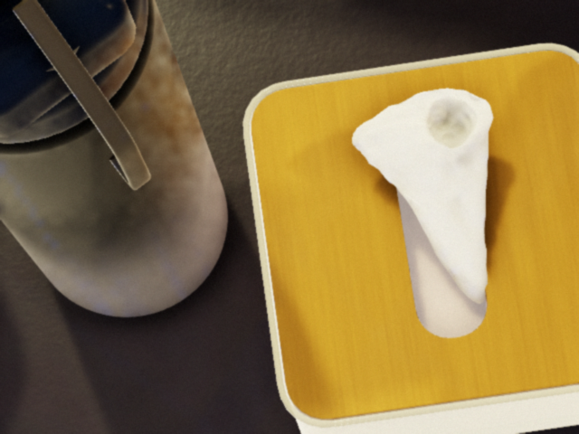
Along the camera's viewing axis, the spot at pixel <162, 219> is 61 centimeters out.
The range from the camera to the spot at pixel <194, 33> is 74 centimeters.
Ranking the spot at pixel <498, 73> and the spot at pixel <517, 20> by depth, the farther comes out as the spot at pixel <517, 20>.
Measured from the camera, the closer of the spot at pixel <8, 409> and the spot at pixel <399, 135> is the spot at pixel <399, 135>.
The spot at pixel <80, 376> has a depth from the camera of 70 centimeters.
Measured in 3D, the distance from the spot at pixel <8, 409> to the spot at pixel <80, 376> is 3 centimeters.
